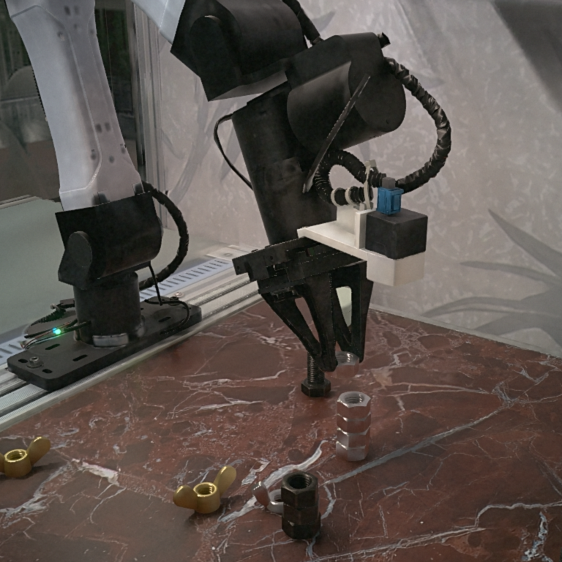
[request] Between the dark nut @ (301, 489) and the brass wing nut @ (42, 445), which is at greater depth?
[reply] brass wing nut
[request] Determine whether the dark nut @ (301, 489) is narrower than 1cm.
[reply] No.
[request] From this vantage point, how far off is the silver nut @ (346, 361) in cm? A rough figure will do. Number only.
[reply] 63
